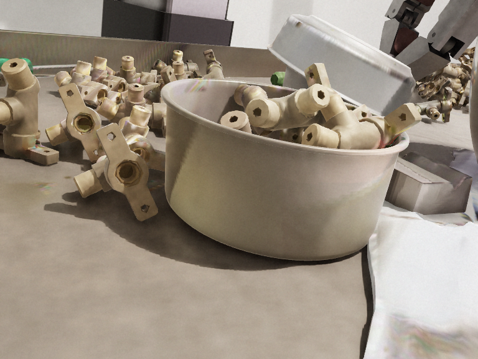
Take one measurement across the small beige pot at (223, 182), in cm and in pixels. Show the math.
True span ≈ 8.5 cm
Edges: (166, 130), (380, 213)
Span in pixels = √((380 - 166)² + (213 - 130)²) = 230 px
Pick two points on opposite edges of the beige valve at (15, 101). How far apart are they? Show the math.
True span ≈ 4.3 cm
Edges: (4, 62), (32, 160)
Span in pixels = √((32 - 4)² + (160 - 62)²) = 102 px
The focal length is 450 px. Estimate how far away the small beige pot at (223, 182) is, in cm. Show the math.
Depth = focal length × true span / span in pixels = 450 × 8.5 / 230 = 16.6 cm
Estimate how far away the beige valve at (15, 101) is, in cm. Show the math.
Depth = focal length × true span / span in pixels = 450 × 4.3 / 102 = 19.0 cm
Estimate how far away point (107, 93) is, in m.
0.298
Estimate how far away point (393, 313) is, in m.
0.135
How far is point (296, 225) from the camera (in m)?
0.153
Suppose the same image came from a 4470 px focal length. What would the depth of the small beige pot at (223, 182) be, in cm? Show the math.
Depth = focal length × true span / span in pixels = 4470 × 8.5 / 230 = 165.2 cm
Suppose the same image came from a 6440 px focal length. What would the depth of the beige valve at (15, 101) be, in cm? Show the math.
Depth = focal length × true span / span in pixels = 6440 × 4.3 / 102 = 271.5 cm
